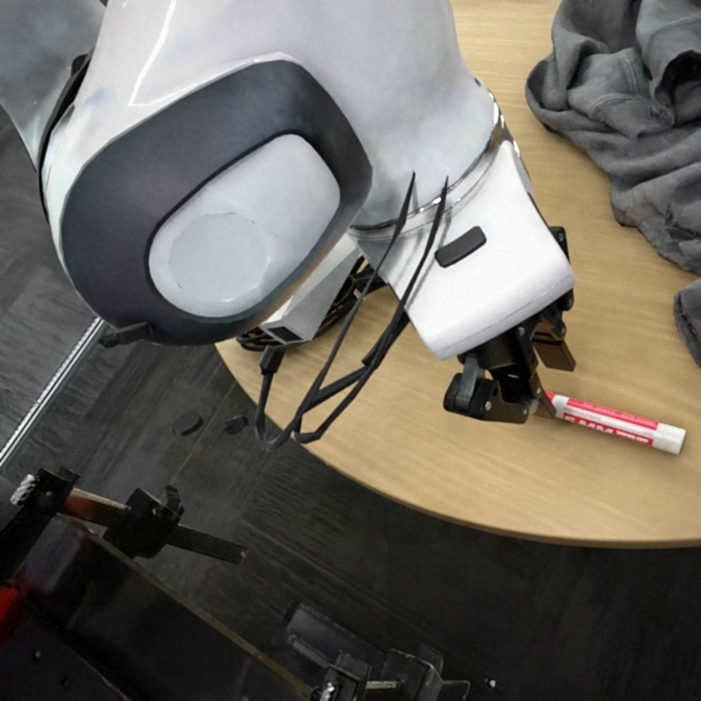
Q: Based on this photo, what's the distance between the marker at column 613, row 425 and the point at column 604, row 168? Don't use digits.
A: two hundred thirty-nine millimetres
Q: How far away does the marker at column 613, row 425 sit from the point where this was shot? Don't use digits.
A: four hundred forty millimetres
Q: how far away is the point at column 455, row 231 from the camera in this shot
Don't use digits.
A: two hundred forty-two millimetres
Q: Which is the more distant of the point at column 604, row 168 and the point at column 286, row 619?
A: the point at column 286, row 619
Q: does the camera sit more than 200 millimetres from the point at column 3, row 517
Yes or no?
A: yes
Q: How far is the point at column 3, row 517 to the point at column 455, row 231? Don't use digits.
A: three hundred thirty millimetres
